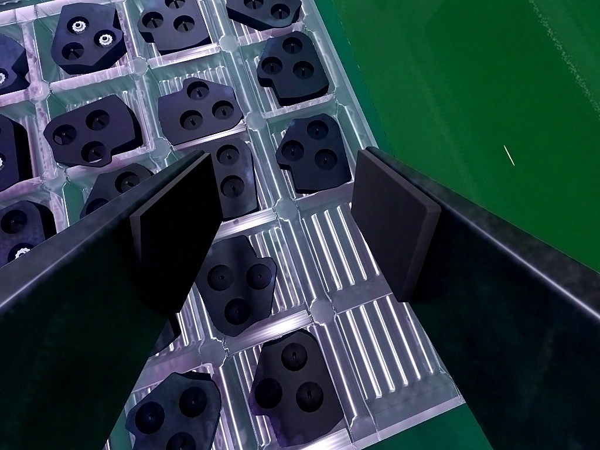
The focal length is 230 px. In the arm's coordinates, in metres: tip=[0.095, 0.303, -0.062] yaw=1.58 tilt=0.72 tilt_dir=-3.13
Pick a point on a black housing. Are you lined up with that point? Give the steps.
Black housing: at (298, 150)
Going straight down, the gripper lands at: (288, 206)
Error right in the picture ≈ 0.007 m
Error up in the picture ≈ 0.035 m
Picture right, in the arm's axes = (cos(yaw), sin(yaw)) = (cos(1.58), sin(1.58)) = (-0.009, 1.000)
Picture up, in the arm's axes = (-sin(yaw), cos(yaw)) = (-1.000, -0.009)
Move = error right · picture right + error up · picture up = 0.007 · (-0.009, 1.000) + 0.035 · (-1.000, -0.009) = (-0.035, 0.007) m
Target = tip + move = (0.095, 0.303) + (-0.035, 0.007) = (0.060, 0.310) m
Length of the move = √((-0.035)² + 0.007²) = 0.036 m
Lined up (within 0.02 m)? 0.036 ≥ 0.02, so no
